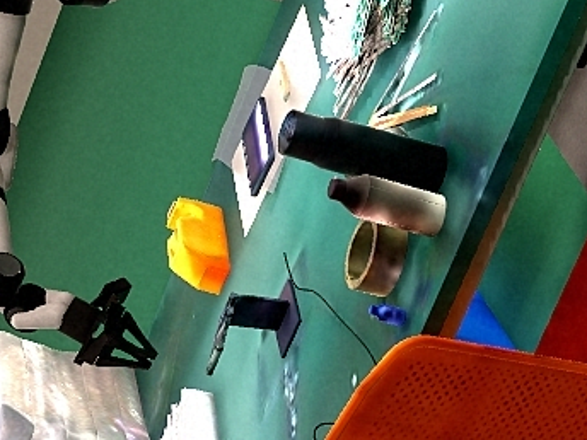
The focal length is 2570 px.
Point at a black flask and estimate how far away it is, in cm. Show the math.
Position in the image: (355, 157)
Endpoints: (280, 130), (445, 174)
Size in the image = sqrt((445 - 280)^2 + (174 - 130)^2) = 171 px
Actual size ≈ 21.4 cm
Distance from the camera = focal length * actual size / size in the image = 2570 * 21.4 / 171 = 321.6 cm
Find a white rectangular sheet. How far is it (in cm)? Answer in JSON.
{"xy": [297, 53], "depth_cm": 388.9}
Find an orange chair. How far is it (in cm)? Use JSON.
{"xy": [488, 393], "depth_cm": 309.4}
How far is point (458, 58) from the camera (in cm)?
327.3
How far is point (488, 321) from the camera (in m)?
4.911
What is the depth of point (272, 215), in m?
3.797
